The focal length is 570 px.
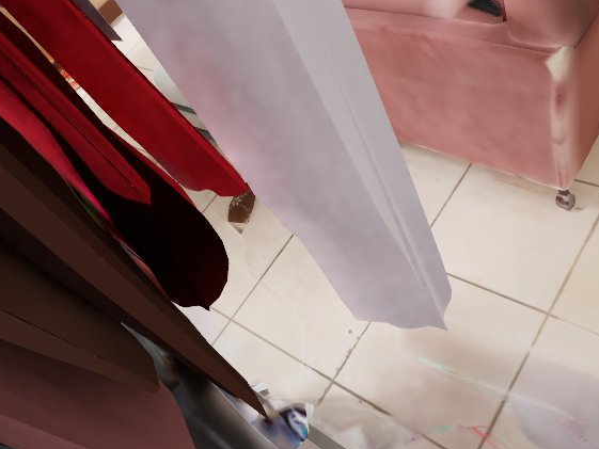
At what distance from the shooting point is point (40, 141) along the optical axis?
2.223 ft

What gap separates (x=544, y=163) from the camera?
1.15m

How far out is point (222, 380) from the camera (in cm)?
72.2

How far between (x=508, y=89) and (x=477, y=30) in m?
0.12

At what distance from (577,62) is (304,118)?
60.5 cm

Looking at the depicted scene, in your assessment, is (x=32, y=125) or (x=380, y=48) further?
(x=380, y=48)

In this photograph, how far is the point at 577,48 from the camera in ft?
3.15

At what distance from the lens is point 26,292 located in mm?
520

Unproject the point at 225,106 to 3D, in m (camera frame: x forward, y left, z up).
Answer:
(0.698, 0.088, 0.144)

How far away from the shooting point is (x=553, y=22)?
35.57 inches

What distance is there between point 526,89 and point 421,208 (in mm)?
387

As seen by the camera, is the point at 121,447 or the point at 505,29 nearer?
the point at 121,447

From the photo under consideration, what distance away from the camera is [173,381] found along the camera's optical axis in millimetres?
742

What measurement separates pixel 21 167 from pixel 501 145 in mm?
982

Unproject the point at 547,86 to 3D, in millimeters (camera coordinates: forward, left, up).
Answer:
(984, -441, 245)

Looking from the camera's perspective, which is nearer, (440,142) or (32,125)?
(32,125)

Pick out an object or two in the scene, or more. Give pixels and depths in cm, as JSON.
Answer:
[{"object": "dark brown garment", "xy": [61, 226], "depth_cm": 50.1}]

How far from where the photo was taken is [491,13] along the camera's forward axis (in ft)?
3.31
